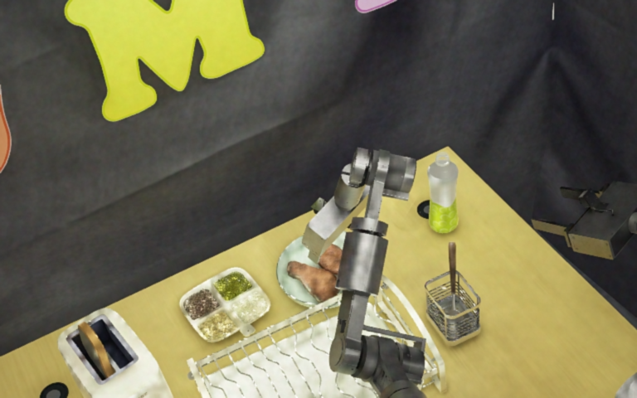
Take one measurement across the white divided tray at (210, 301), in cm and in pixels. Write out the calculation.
True size: about 16.4 cm
Edge pixels: (195, 329), (259, 286)
Size in pixels = sqrt((259 - 195)^2 + (329 - 286)^2) = 77 px
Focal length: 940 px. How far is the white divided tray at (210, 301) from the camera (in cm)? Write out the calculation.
Depth = focal length * true size / size in pixels = 940 * 16.4 / 77 = 200.2 cm
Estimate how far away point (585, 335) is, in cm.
182.3
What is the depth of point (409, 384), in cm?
140.6
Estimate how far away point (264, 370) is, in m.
1.80
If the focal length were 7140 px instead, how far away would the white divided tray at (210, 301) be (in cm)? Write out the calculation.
Depth = focal length * true size / size in pixels = 7140 * 16.4 / 77 = 1520.7 cm
